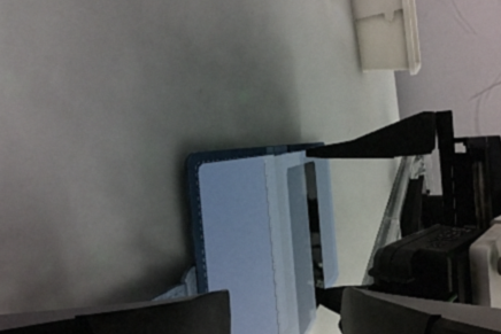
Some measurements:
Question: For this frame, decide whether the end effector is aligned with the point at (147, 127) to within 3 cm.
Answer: no

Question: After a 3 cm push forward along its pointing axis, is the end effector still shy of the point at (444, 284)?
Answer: no

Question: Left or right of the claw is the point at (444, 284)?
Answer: right

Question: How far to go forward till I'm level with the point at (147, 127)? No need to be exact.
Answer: 4 cm

